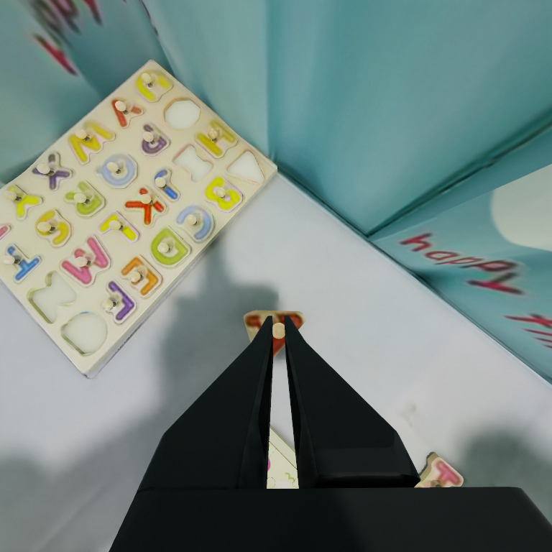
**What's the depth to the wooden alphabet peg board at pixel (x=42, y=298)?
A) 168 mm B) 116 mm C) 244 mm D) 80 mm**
A

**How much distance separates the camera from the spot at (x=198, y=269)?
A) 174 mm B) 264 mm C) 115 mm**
A

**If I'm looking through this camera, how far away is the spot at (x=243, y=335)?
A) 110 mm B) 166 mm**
B

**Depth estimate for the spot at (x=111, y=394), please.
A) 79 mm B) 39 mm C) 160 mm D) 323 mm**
C

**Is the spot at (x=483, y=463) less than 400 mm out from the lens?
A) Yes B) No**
A

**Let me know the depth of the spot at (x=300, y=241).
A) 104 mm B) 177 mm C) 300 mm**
B

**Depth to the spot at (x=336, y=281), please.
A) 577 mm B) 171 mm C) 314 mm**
B

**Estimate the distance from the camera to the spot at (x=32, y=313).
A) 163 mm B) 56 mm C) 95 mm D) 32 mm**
A

